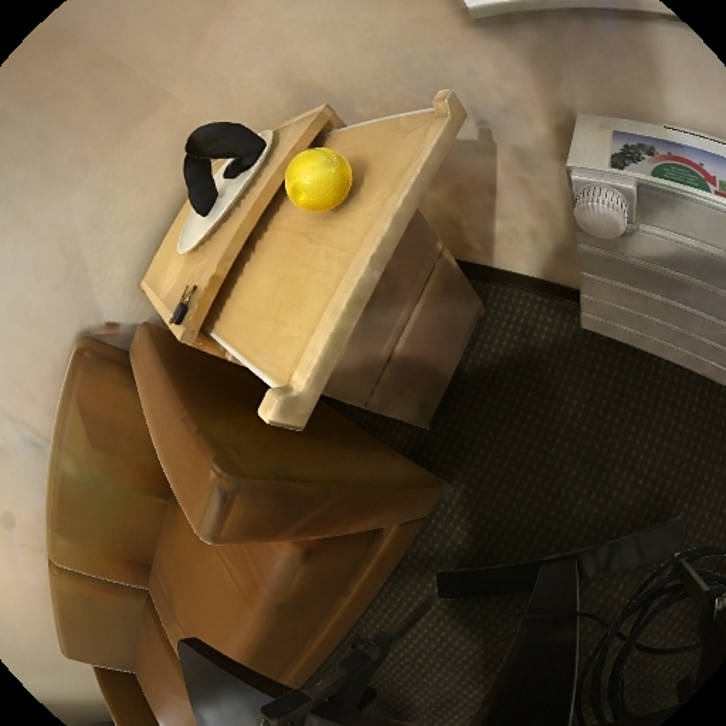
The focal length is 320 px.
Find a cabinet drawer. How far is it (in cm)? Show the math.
Pixel: (411, 390)
Endpoints: (395, 418), (464, 276)
Span in pixels = sqrt((464 - 395)^2 + (418 - 276)^2) = 158 px
Real span ≈ 37.7 cm
Distance = focal length * real span / span in pixels = 320 * 37.7 / 158 = 76.4 cm
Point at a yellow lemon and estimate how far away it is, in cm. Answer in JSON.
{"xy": [325, 177], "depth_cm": 26.1}
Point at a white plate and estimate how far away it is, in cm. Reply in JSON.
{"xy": [189, 233], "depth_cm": 50.4}
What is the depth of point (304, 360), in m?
0.257
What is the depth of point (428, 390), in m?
0.792
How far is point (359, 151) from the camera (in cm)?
33.0
